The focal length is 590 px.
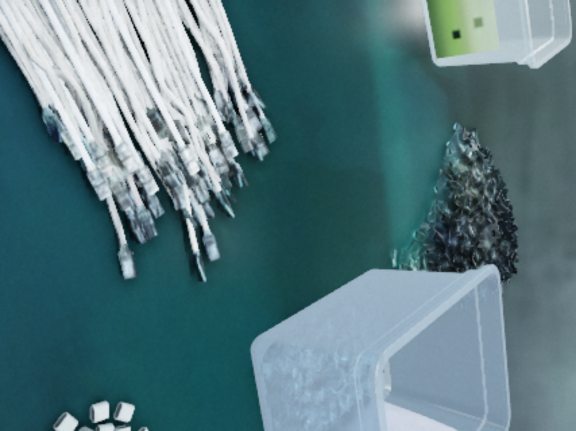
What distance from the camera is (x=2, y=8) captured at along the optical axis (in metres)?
0.298

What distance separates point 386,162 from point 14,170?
373 millimetres

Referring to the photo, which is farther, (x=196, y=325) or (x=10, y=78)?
(x=196, y=325)

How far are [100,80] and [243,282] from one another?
183 mm

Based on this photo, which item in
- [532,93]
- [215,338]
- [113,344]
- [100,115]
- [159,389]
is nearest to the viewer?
[100,115]

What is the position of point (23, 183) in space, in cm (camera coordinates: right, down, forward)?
(-14.3, -1.7, 32.0)

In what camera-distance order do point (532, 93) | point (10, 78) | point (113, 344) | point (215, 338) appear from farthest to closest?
point (532, 93) > point (215, 338) > point (113, 344) > point (10, 78)

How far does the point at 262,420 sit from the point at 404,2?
43.6 cm

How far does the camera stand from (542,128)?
37.40 inches

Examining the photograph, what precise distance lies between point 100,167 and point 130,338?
0.363ft

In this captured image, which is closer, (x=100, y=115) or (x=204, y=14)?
(x=100, y=115)

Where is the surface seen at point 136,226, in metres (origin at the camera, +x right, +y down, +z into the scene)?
(-0.092, 0.007, 0.361)

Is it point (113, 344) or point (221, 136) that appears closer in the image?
point (113, 344)

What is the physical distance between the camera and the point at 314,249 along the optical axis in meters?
0.512

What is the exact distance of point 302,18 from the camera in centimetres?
49.2

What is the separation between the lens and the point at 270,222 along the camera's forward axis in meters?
0.468

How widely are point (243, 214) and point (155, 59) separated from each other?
133 millimetres

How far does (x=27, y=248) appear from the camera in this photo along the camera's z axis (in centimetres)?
32.3

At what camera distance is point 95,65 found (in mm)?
347

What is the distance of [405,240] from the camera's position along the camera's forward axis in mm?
628

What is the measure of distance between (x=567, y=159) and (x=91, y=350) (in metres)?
0.952

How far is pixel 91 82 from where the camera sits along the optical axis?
32.8 cm

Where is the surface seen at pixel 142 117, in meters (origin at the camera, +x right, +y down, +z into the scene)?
(-0.089, -0.060, 0.360)
